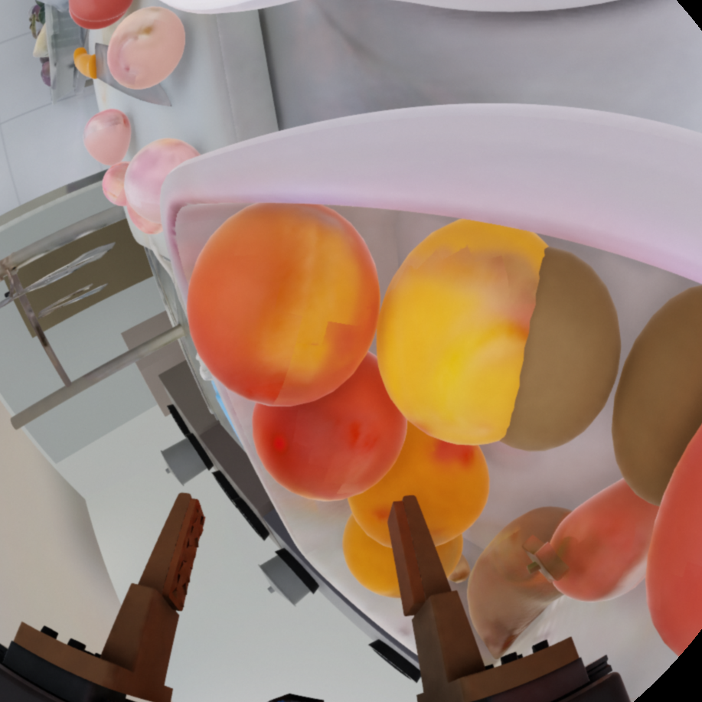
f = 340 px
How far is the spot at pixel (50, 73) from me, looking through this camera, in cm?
~47.1 centimetres.
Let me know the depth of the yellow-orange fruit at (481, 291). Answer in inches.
~2.6 inches.
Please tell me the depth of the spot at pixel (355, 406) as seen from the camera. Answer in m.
~0.095 metres.
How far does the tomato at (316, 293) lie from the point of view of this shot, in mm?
~67 millimetres.
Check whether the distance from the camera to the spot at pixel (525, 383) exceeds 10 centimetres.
No.
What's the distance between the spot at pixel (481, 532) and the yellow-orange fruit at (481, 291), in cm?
~18.5 centimetres.
